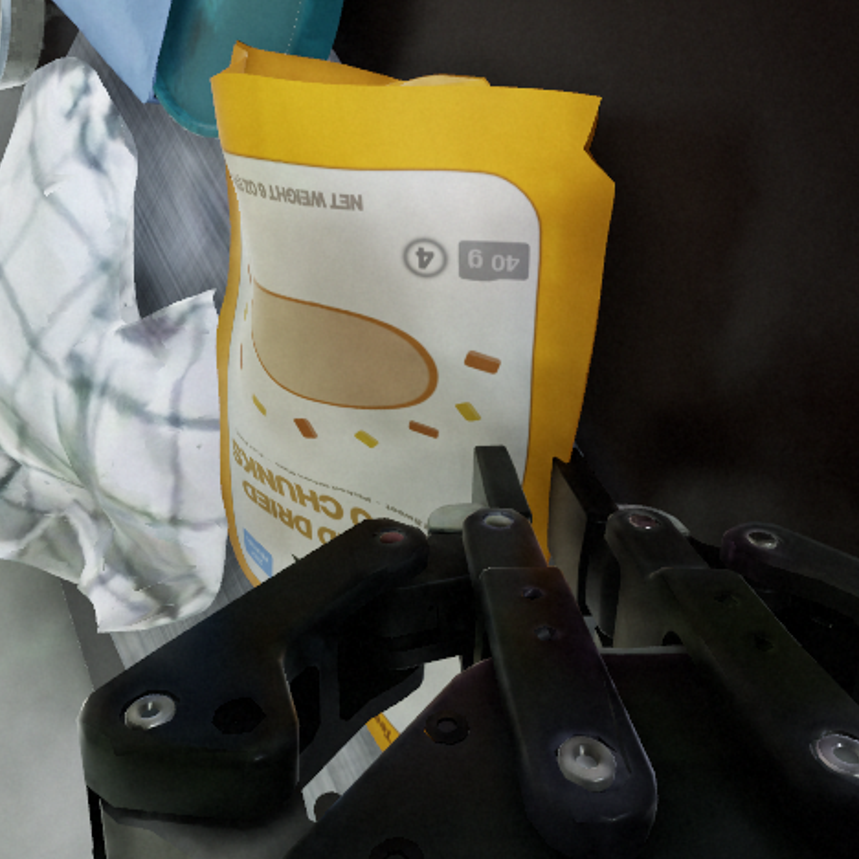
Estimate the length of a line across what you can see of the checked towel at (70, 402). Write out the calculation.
True size: about 23.4 cm
Opposite edges: (55, 59), (79, 590)
Apparent size = sqrt((79 - 55)^2 + (590 - 59)^2) = 532 px
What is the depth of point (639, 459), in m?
0.182
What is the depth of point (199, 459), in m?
0.267
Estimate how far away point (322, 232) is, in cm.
15.2
